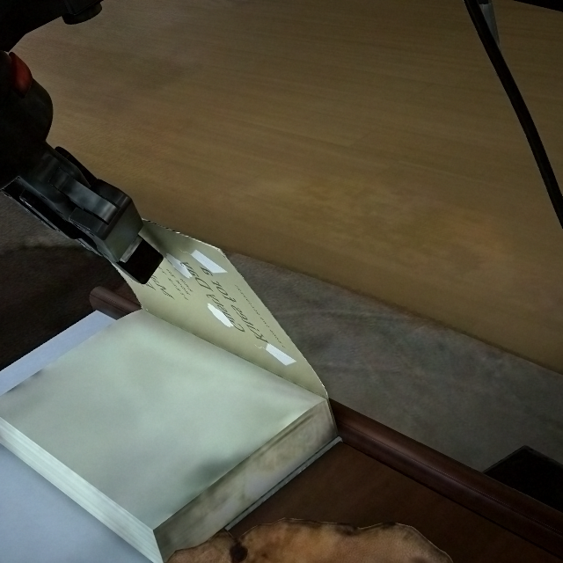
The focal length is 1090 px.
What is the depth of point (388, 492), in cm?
63.4
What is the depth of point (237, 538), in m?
0.556
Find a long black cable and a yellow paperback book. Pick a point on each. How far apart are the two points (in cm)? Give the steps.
Long black cable: at (537, 155), depth ≈ 64.9 cm
Yellow paperback book: at (222, 391), depth ≈ 70.0 cm
Gap in the image plane ≈ 24.0 cm
Depth gap = 70.0 − 64.9 = 5.1 cm
Straight-line distance = √(gap in the image plane² + depth gap²) = √(24.0² + 5.1²) = 24.5 cm
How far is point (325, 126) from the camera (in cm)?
213.6
